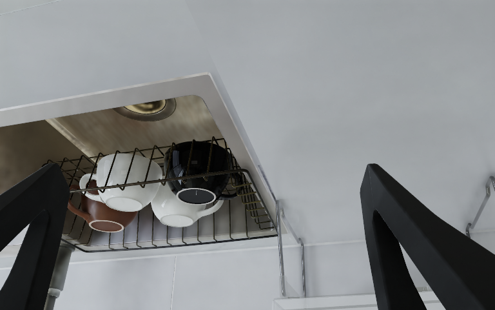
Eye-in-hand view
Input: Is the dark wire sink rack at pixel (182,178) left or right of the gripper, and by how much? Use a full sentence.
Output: Relative to the jaws, the side-to-side position of the dark wire sink rack at pixel (182,178) is 2.8 in left.
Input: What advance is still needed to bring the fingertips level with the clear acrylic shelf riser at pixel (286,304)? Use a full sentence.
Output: For the fingertips to be even with the clear acrylic shelf riser at pixel (286,304), the arm must advance 5.7 in.
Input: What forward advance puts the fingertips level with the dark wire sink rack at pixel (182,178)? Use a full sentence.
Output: The forward offset of the dark wire sink rack at pixel (182,178) from the gripper's fingertips along the approach axis is 10.3 in.
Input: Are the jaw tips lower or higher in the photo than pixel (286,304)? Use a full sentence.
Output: The jaw tips are higher in the photo.
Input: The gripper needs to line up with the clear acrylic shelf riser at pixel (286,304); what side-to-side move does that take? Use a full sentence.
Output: The lateral shift required before the jaws line up with the clear acrylic shelf riser at pixel (286,304) is 2.4 in right.
